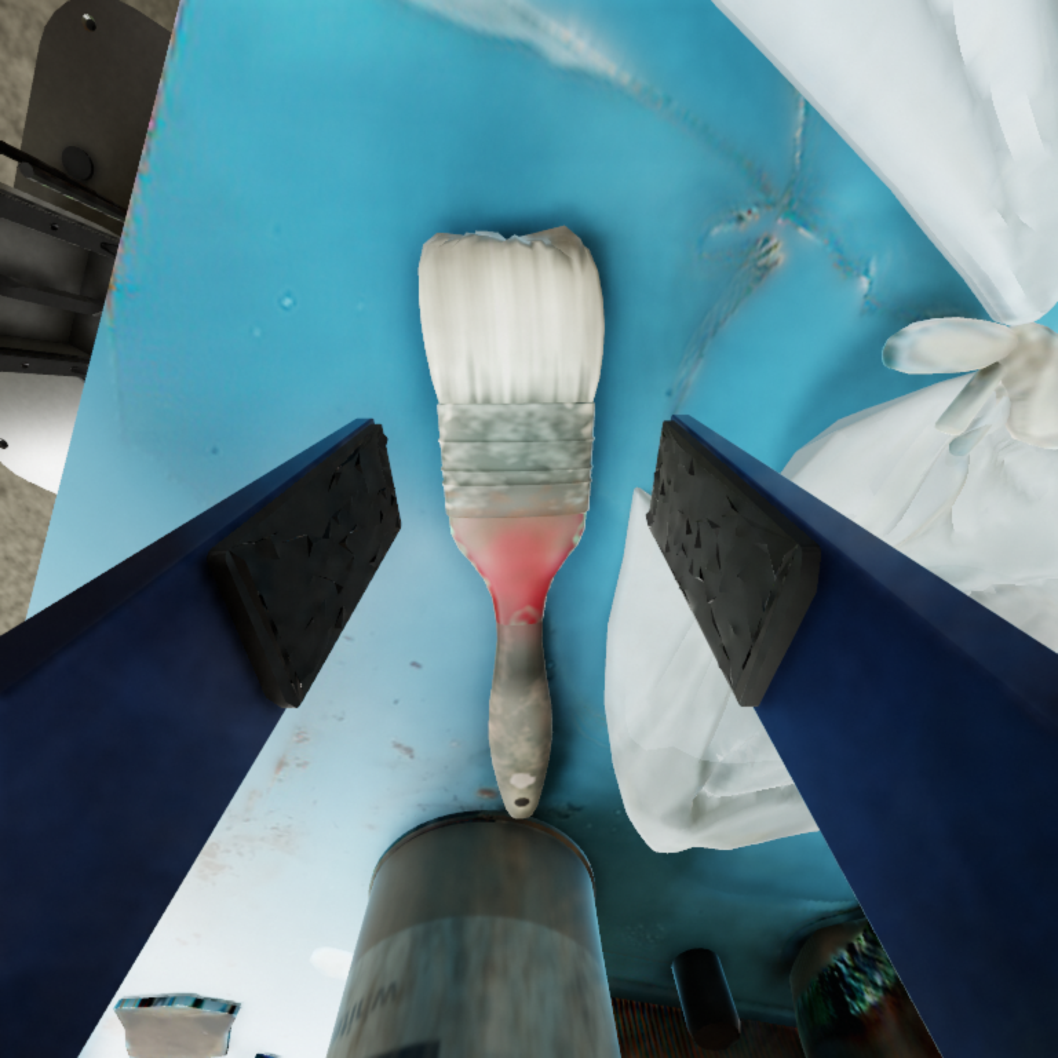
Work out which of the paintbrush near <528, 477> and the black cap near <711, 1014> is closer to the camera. the paintbrush
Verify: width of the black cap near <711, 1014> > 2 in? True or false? False
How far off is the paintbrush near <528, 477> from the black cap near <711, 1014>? I'd say 10.6 in.
